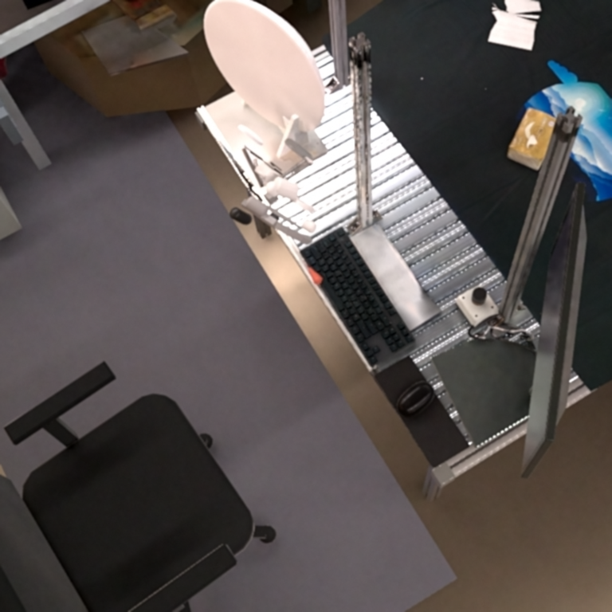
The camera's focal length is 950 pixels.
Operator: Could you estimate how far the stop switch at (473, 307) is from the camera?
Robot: The picture puts the stop switch at (473, 307) at a depth of 2.30 metres.
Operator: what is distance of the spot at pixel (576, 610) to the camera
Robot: From where the picture was taken, the spot at pixel (576, 610) is about 2.78 metres away.
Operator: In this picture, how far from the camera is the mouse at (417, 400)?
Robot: The picture puts the mouse at (417, 400) at a depth of 2.24 metres.
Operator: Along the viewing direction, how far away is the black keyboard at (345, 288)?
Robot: The depth at the black keyboard at (345, 288) is 2.37 metres.
